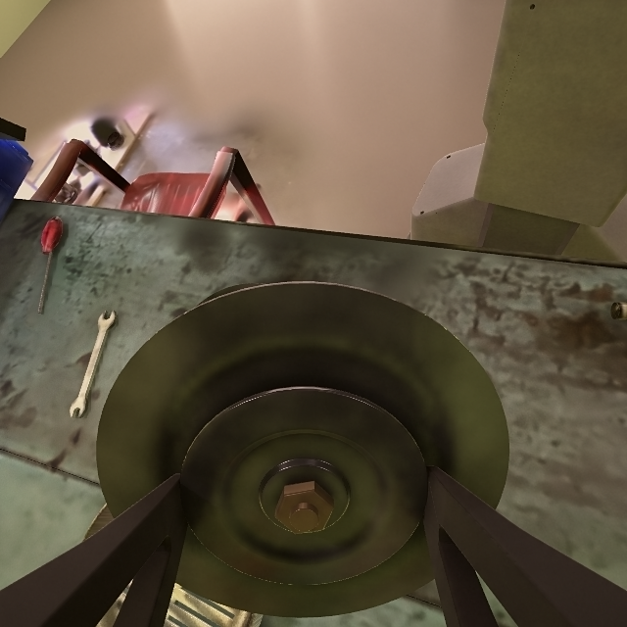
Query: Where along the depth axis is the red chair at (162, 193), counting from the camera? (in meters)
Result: 1.24 meters
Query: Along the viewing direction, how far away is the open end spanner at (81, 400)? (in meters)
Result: 0.31 meters
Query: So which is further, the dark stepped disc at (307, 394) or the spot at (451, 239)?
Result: the spot at (451, 239)
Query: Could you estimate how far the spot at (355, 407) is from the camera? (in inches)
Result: 4 inches
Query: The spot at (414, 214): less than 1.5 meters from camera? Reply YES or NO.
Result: YES
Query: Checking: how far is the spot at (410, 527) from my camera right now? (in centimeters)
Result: 11 centimeters
